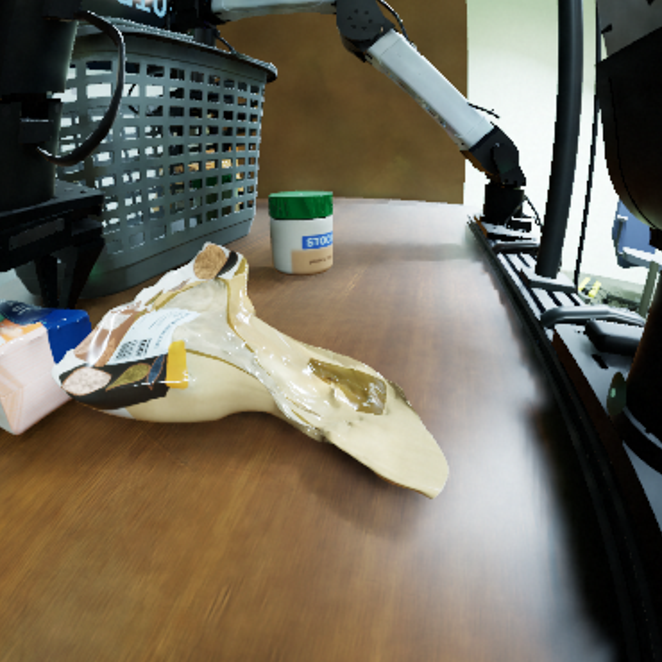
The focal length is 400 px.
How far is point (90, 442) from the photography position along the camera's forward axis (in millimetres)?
174

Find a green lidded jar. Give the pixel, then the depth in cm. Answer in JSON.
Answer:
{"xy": [310, 253], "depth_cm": 39.9}

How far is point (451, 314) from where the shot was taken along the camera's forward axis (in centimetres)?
32.0

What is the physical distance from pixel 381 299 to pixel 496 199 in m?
0.307

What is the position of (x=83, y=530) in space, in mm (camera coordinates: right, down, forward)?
(-101, 78, 124)

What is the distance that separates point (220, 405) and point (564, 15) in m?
0.406

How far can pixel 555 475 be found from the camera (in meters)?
0.152

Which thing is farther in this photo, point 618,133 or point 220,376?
point 220,376

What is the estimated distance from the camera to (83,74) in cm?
25.5

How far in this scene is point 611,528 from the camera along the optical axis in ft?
0.370

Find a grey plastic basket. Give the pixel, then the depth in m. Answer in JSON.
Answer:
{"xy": [156, 251], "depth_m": 0.409}

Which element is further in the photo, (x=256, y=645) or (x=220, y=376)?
(x=220, y=376)

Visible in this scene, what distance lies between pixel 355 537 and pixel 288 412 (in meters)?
0.061

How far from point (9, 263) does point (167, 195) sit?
28.1cm

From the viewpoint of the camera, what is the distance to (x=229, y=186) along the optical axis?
519mm

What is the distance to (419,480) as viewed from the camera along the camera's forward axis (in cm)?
13.5

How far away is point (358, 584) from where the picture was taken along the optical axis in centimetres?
11.2

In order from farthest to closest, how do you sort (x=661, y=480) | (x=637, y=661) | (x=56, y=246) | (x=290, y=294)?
(x=290, y=294) → (x=56, y=246) → (x=661, y=480) → (x=637, y=661)

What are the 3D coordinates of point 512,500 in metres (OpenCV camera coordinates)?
(0.076, 0.068, 0.142)
